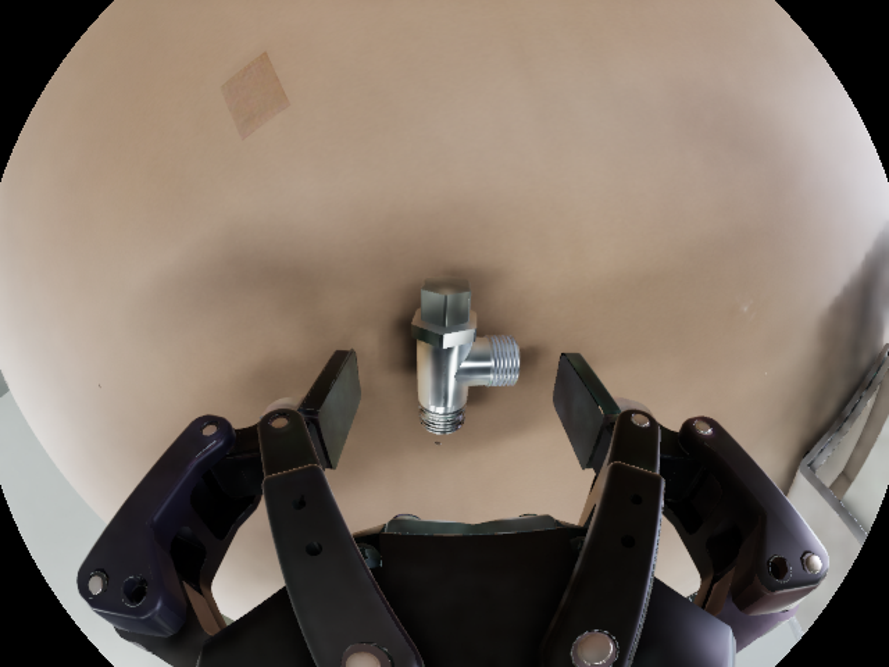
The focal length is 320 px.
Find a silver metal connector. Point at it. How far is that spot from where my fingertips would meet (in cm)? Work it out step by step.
Where the fingertips would meet: pixel (461, 368), depth ≈ 12.1 cm
Silver metal connector: pixel (441, 410), depth ≈ 11.5 cm
Forward = object depth - fingertip depth = 11.5 - 12.1 = -0.6 cm
Right of the fingertips ≈ -0.8 cm
Down from the fingertips ≈ 1.5 cm
Straight-line distance = sqrt(forward^2 + right^2 + down^2) = sqrt((-0.6)^2 + (-0.8)^2 + 1.5^2) = 1.8 cm
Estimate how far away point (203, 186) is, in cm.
9.6
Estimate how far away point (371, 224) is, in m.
0.107
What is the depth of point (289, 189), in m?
0.100
